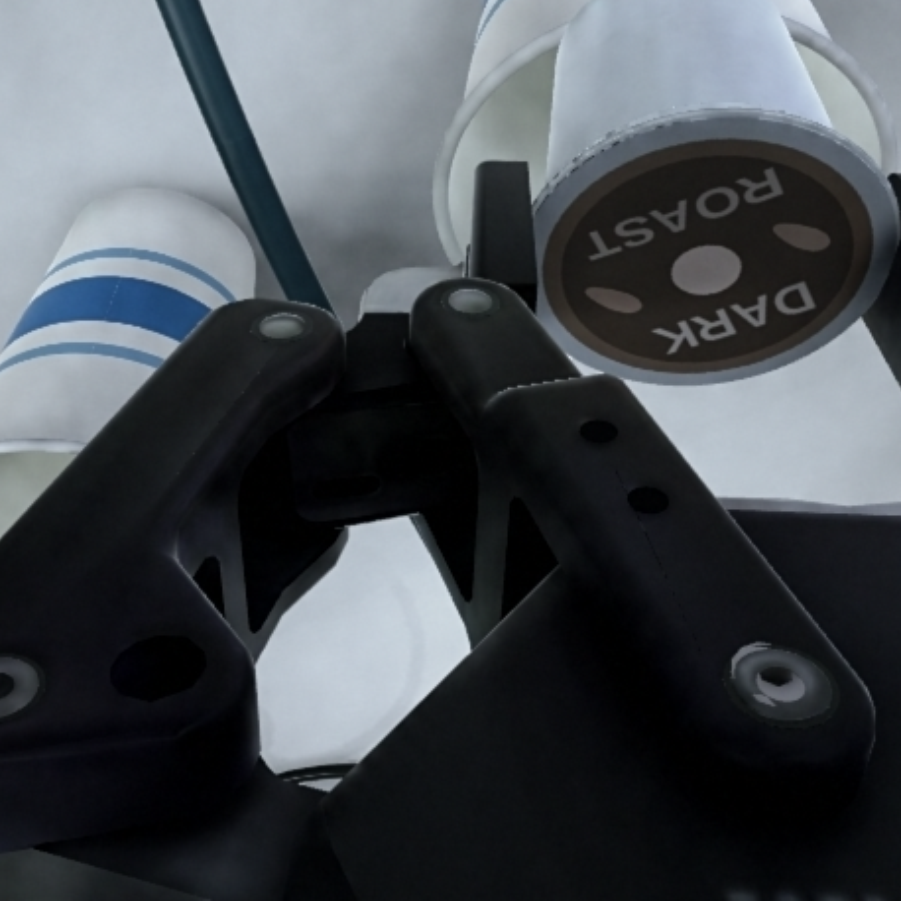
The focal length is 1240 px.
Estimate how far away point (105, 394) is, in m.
0.313
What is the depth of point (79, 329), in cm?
33.0
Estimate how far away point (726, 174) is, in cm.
15.1
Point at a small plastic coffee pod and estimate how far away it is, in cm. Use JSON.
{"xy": [728, 240], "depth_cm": 15.8}
